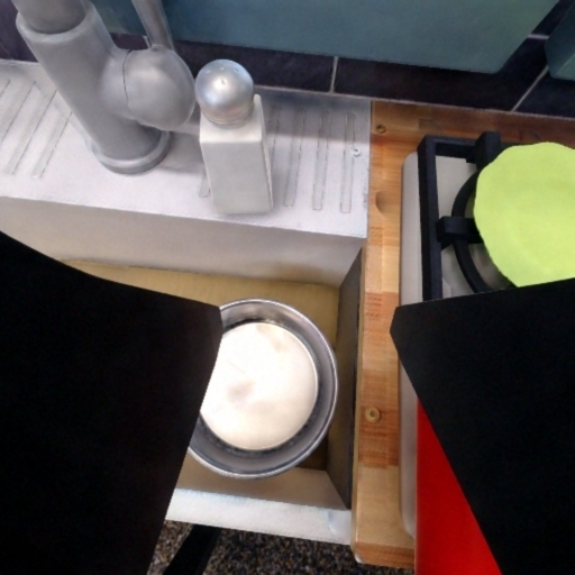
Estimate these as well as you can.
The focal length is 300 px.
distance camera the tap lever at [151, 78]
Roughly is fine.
15 centimeters
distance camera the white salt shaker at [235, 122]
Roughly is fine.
13 centimeters
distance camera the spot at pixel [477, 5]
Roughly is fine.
14 centimeters
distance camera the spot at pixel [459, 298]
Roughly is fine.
7 centimeters
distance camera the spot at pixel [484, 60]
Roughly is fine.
16 centimeters
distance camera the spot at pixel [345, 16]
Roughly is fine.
15 centimeters
